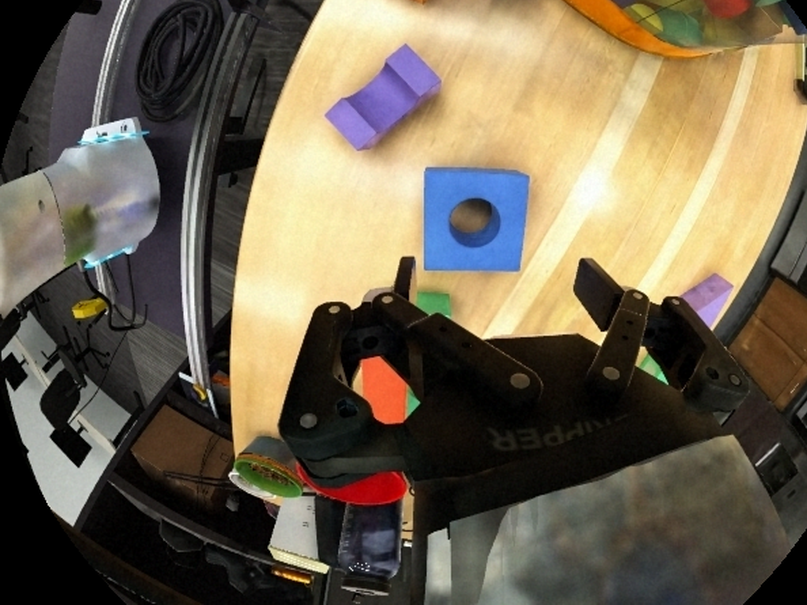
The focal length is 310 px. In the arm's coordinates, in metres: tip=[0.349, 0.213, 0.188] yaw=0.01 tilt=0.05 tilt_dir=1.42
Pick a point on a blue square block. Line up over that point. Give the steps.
Blue square block: at (487, 252)
Where the gripper would land: (473, 215)
Error right in the picture: about 0.007 m
Error up in the picture: about -0.019 m
Picture right, in the arm's axes = (cos(yaw), sin(yaw)) = (cos(0.01), sin(0.01)) = (1.000, 0.010)
Picture up, in the arm's axes = (-sin(yaw), cos(yaw)) = (-0.010, 1.000)
Move = error right * picture right + error up * picture up = 0.007 * (1.000, 0.010) + (-0.019) * (-0.010, 1.000) = (0.007, -0.019) m
Target = tip + move = (0.349, 0.213) + (0.007, -0.019) = (0.356, 0.194) m
Distance to move = sqrt(0.007^2 + (-0.019)^2) = 0.02025 m
Lined up to begin with (within 0.02 m)? 0.02025 >= 0.02, so no
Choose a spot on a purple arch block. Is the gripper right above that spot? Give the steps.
Purple arch block: at (356, 113)
Where the gripper would land: (473, 215)
Error right in the picture: about -0.085 m
Error up in the picture: about 0.084 m
Picture right, in the arm's axes = (cos(yaw), sin(yaw)) = (cos(0.01), sin(0.01)) = (1.000, 0.010)
Picture up, in the arm's axes = (-sin(yaw), cos(yaw)) = (-0.010, 1.000)
Move = error right * picture right + error up * picture up = -0.085 * (1.000, 0.010) + 0.084 * (-0.010, 1.000) = (-0.086, 0.083) m
Target = tip + move = (0.349, 0.213) + (-0.086, 0.083) = (0.263, 0.296) m
Distance to move = sqrt((-0.086)^2 + 0.083^2) = 0.120 m
Lined up (within 0.02 m)? 0.120 >= 0.02, so no
